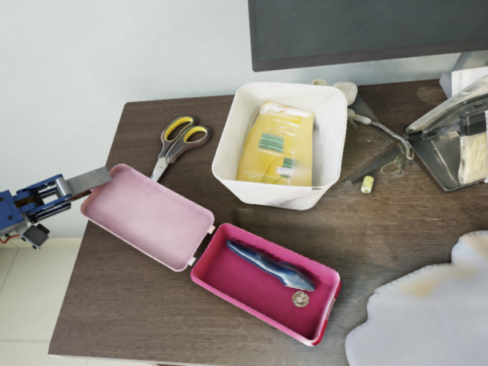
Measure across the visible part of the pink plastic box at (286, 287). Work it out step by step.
Physical size ≈ 16.3 cm
Opposite edges: (208, 244), (330, 312)
Size in the image = √((330 - 208)² + (312 - 244)²) = 140 px
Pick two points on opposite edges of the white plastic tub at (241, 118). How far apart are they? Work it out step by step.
Physical size ≈ 18.7 cm
Opposite edges: (271, 205), (287, 82)
Size in the image = √((287 - 271)² + (205 - 82)²) = 124 px
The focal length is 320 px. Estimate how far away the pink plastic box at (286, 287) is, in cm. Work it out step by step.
Distance = focal length × physical size / size in the image = 320 × 16.3 / 140 = 37.3 cm
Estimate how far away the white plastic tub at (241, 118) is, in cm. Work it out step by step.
Distance = focal length × physical size / size in the image = 320 × 18.7 / 124 = 48.3 cm
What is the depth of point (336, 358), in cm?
35.1
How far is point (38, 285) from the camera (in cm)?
129.4
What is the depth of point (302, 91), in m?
0.482
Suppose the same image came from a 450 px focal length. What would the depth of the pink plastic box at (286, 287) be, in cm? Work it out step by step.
Distance = focal length × physical size / size in the image = 450 × 16.3 / 140 = 52.4 cm
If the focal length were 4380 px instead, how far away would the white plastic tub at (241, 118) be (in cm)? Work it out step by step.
Distance = focal length × physical size / size in the image = 4380 × 18.7 / 124 = 660.5 cm
